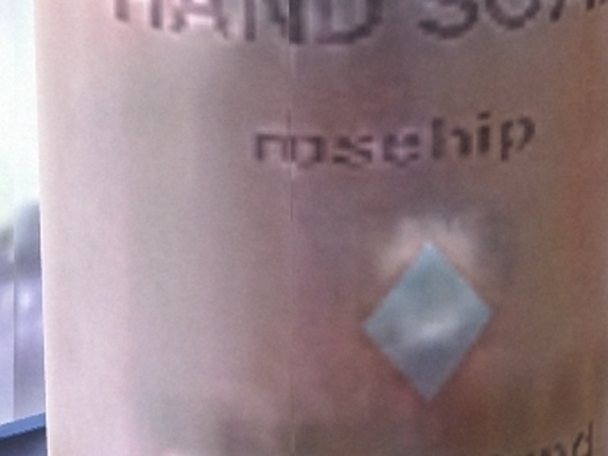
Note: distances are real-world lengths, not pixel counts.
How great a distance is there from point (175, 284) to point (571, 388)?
4.4cm

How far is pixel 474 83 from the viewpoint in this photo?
39.4 centimetres

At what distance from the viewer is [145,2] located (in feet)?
1.29

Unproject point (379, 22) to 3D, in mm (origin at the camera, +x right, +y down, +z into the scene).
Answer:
(7, -20, 389)

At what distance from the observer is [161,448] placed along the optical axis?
16.14 inches

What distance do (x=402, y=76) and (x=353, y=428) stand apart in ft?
0.12

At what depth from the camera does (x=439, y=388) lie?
0.40 m

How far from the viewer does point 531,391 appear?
1.340ft

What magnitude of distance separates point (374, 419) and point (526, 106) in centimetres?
3.6

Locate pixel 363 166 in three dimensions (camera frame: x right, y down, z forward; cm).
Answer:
(0.6, -0.6, 39.4)

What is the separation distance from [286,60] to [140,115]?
18mm

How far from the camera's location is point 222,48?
392 mm

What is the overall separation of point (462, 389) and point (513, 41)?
0.121ft

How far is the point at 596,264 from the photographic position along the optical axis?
412 mm

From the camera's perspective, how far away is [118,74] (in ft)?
1.31

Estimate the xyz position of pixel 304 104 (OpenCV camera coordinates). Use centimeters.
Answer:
(0.0, -1.2, 39.2)

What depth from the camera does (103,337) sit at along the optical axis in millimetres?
412

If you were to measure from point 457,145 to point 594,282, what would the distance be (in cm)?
2.7
